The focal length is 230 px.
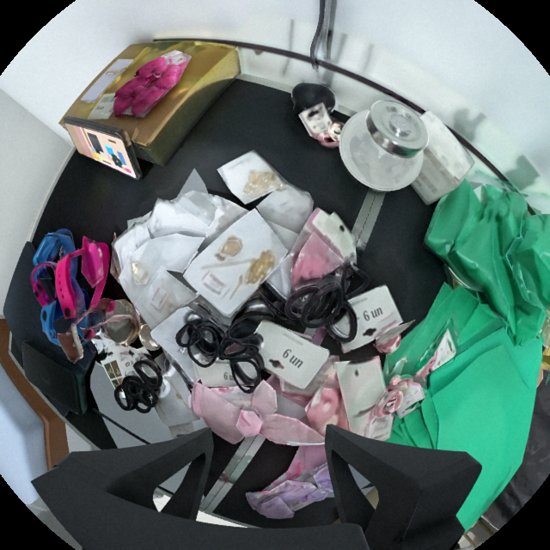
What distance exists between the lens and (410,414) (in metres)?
0.21

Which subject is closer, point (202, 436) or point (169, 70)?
point (202, 436)

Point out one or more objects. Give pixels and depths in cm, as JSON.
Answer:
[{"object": "pale pink bow", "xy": [274, 418], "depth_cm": 17.8}, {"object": "hair tie card", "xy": [302, 366], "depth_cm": 18.3}, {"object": "white jewelry packet", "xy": [240, 253], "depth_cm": 20.1}]

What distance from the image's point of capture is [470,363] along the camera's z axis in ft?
0.64

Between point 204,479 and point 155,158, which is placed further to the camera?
point 155,158

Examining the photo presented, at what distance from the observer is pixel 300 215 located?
0.23 m

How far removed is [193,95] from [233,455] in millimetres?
420

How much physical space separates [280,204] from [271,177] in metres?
0.03

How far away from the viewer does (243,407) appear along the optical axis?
0.19 m

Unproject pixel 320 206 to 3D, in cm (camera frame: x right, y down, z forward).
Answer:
(4.7, -7.2, 23.5)

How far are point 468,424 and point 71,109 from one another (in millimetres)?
680

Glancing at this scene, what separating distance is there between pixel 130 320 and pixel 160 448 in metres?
0.19

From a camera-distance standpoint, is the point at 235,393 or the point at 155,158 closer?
the point at 235,393

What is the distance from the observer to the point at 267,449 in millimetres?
215

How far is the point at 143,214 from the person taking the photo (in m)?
0.23

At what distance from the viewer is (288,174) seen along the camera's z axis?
0.24 meters

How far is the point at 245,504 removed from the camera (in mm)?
207

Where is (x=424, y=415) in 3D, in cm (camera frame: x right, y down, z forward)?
(17.2, 16.2, 19.8)
